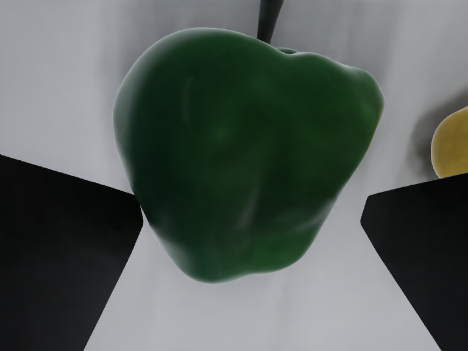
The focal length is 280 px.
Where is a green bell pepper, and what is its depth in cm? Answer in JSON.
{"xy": [238, 134], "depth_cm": 6.1}
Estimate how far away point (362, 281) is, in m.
0.174
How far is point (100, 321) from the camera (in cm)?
15.4
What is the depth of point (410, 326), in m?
0.190
